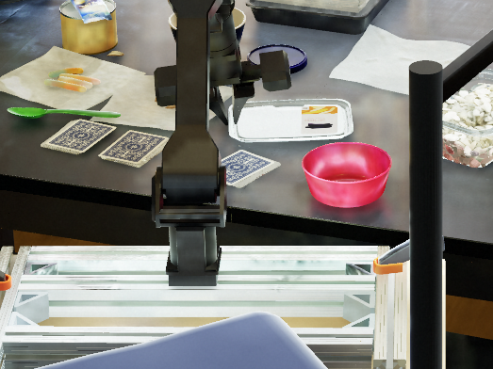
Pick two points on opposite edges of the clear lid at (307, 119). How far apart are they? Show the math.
Physical size ≈ 17.3 cm
Endpoints: (229, 122), (352, 118)
Size in the image = sqrt((352 - 229)^2 + (122 - 118)^2) = 123 px
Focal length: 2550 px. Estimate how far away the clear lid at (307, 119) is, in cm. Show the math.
Depth = focal length * physical size / size in the image = 2550 * 17.3 / 123 = 358.7 cm
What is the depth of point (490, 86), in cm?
356.1
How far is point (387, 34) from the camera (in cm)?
383.3
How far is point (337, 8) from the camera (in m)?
3.861
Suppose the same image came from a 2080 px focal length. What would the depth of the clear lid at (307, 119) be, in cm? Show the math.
Depth = focal length * physical size / size in the image = 2080 * 17.3 / 123 = 292.6 cm
